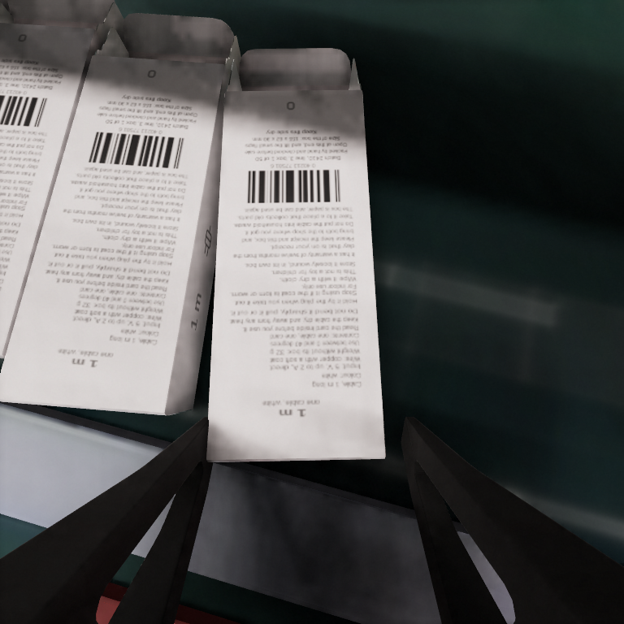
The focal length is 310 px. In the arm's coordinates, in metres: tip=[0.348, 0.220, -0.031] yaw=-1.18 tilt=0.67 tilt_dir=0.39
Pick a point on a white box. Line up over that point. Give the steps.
White box: at (292, 248)
Spot straight below the gripper: (309, 422)
Offset right in the image ~ -0.007 m
Offset up in the image ~ 0.070 m
Image right, in the arm's axes = (cos(yaw), sin(yaw)) = (cos(-1.18), sin(-1.18)) = (0.381, -0.925)
Image up, in the arm's axes = (-sin(yaw), cos(yaw)) = (0.925, 0.381)
Move = offset right * image right + offset up * image up = -0.007 * (0.381, -0.925) + 0.070 * (0.925, 0.381) = (0.062, 0.033) m
New position = tip + move = (0.348, 0.220) + (0.062, 0.033) = (0.410, 0.253) m
Distance to move = sqrt(0.062**2 + 0.033**2) = 0.070 m
Already lined up (within 0.02 m)? 0.070 >= 0.02, so no
